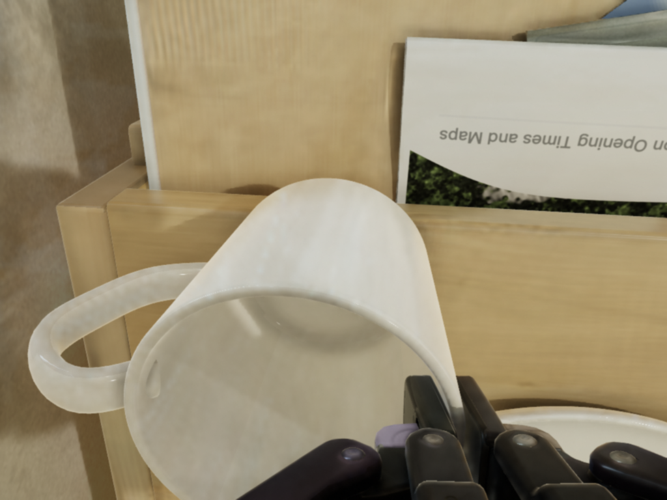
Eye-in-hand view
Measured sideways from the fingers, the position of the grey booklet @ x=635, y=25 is 0.087 m right.
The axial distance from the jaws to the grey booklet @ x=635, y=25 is 0.077 m.
